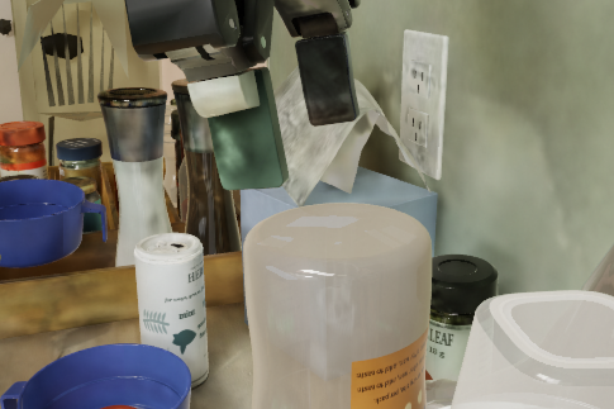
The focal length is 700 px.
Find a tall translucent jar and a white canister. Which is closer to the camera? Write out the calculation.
Tall translucent jar: pixel (370, 272), depth: about 25.5 cm
White canister: pixel (180, 303), depth: about 50.3 cm
Compare the depths: 25.5 < 50.3
Closer: tall translucent jar
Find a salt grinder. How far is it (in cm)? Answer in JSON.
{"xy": [133, 148], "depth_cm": 62.4}
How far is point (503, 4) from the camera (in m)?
0.454
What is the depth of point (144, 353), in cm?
49.0
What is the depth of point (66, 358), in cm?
47.5
